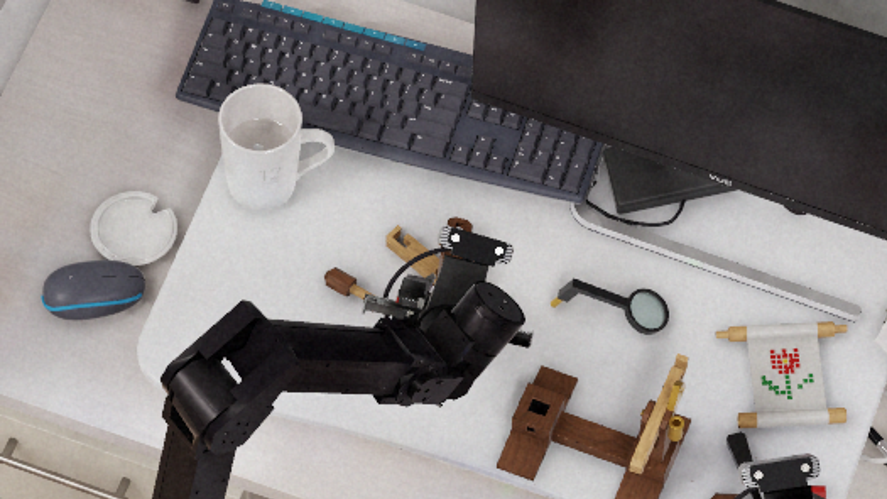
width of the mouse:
6 cm
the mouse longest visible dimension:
11 cm
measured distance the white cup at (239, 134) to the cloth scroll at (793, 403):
63 cm
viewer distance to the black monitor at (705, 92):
433 cm
